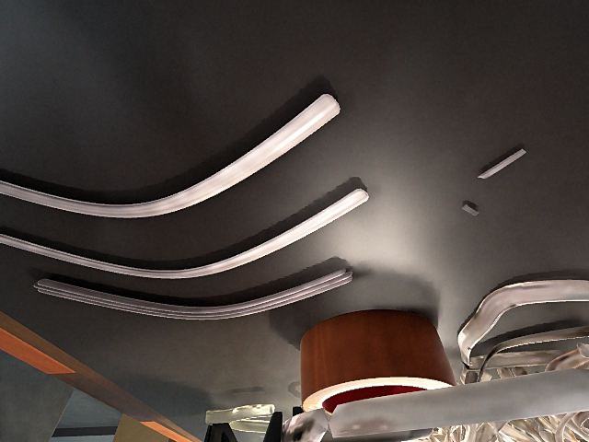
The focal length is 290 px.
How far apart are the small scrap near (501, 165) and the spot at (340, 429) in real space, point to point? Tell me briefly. About 10.8 cm.
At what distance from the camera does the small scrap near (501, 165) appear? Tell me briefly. 11.2 cm or so.
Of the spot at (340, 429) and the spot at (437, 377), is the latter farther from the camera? yep
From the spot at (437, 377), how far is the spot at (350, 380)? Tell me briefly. Straight line: 4.9 cm.
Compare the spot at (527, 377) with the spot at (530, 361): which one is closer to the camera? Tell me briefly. Should be the spot at (527, 377).
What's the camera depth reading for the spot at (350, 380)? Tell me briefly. Roughly 16.2 cm from the viewpoint.
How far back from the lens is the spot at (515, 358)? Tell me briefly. Roughly 23.1 cm.
